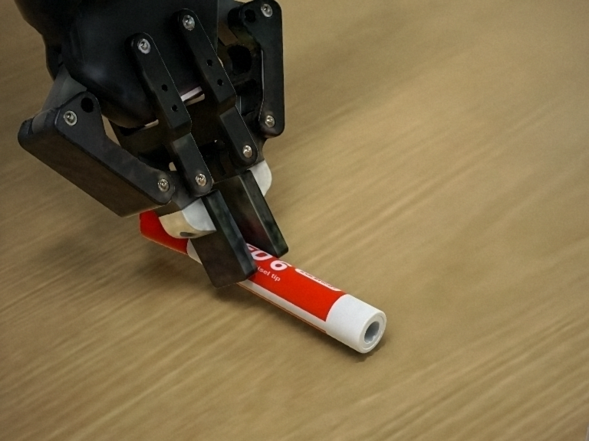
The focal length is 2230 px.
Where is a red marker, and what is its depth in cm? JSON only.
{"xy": [272, 273], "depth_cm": 89.0}
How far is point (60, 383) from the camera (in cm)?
86.2
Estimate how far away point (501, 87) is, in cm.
105.0
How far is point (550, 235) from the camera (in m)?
0.951
